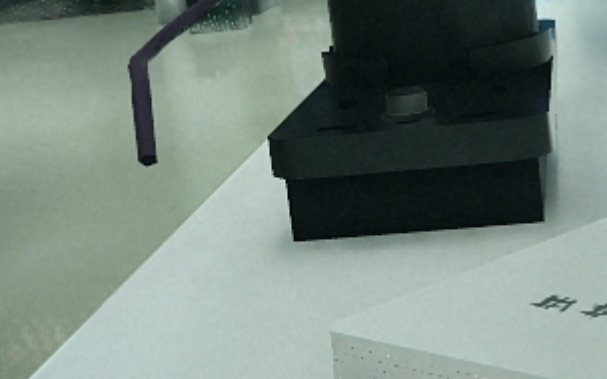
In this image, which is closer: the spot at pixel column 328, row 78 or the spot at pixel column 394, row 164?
The spot at pixel column 394, row 164.
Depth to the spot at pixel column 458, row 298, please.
0.259 m.
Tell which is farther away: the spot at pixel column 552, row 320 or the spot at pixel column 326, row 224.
The spot at pixel column 326, row 224.
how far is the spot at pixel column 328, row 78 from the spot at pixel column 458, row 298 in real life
0.183 m.
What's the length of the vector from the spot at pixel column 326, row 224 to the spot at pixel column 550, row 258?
0.096 m.
